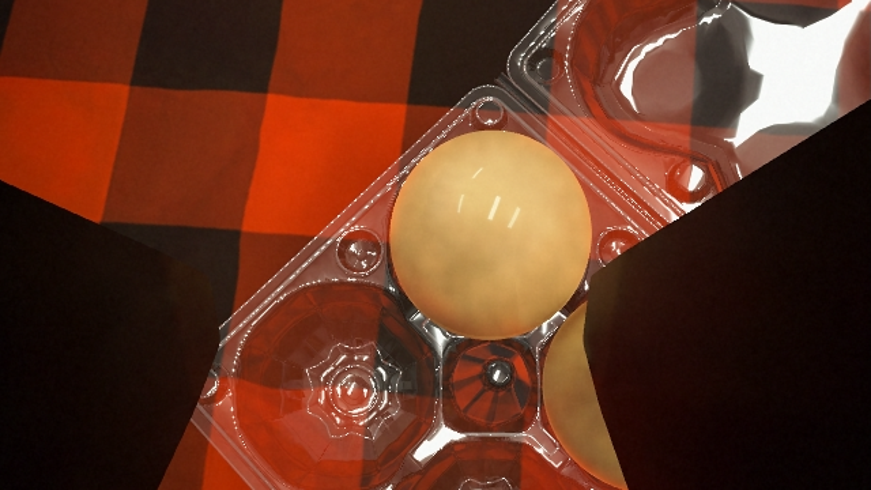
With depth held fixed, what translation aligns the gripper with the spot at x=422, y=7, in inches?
right by 0.0 inches, up by 0.2 inches

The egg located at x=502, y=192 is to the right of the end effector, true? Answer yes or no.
yes

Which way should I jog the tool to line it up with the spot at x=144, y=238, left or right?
left

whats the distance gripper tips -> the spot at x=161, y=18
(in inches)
6.3 inches

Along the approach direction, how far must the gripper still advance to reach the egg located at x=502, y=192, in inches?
1.5 inches

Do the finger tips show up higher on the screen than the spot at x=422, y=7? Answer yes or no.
no

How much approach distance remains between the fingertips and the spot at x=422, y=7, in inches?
5.6 inches

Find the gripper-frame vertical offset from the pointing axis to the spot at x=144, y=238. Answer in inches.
down by 1.8 inches

